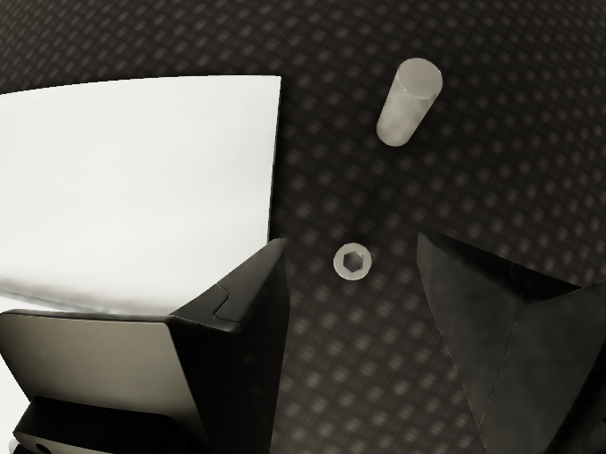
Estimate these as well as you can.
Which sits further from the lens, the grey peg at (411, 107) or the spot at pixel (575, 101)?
the spot at pixel (575, 101)
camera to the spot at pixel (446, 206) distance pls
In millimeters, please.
about 160 millimetres
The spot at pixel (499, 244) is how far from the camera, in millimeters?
about 156 millimetres
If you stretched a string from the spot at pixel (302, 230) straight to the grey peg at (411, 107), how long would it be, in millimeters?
about 68 millimetres
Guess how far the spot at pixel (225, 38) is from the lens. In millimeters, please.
about 174 millimetres
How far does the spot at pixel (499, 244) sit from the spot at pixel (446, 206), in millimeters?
about 31 millimetres
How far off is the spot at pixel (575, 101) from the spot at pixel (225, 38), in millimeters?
about 190 millimetres
